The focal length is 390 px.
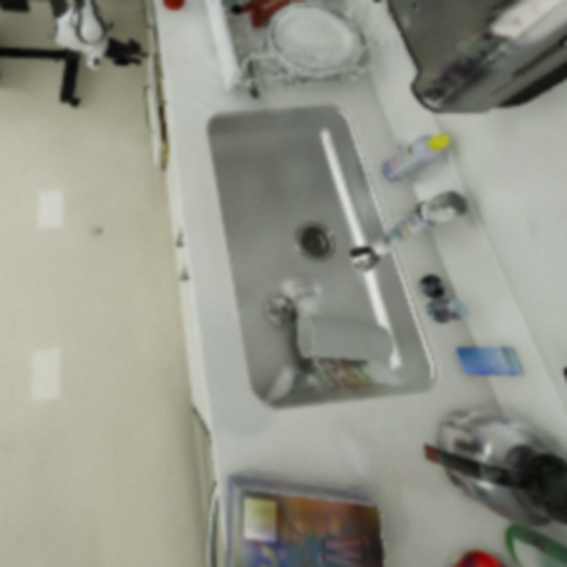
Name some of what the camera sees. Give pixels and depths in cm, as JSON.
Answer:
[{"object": "green white container", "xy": [530, 548], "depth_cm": 105.8}]

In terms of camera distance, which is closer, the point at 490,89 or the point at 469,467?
the point at 490,89

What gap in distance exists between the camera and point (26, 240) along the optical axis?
5.122 ft

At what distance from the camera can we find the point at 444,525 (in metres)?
1.079

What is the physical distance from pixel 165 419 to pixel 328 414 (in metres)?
0.917

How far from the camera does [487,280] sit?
1.063m

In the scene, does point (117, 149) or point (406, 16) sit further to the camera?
point (117, 149)

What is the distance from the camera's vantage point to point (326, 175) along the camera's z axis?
1.267m

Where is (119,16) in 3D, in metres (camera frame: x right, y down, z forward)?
(-0.913, -1.526, 1.793)

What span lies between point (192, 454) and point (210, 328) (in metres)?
0.950

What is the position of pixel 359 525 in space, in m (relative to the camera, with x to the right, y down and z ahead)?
(0.088, 0.390, 0.953)

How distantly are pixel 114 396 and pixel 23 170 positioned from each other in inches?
42.91

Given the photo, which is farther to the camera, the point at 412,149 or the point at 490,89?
the point at 412,149

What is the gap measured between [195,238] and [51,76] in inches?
60.14

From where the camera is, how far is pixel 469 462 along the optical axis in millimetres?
954

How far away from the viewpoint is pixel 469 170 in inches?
40.02

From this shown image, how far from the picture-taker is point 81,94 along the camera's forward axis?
66.45 inches

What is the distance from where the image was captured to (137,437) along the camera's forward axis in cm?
167.1
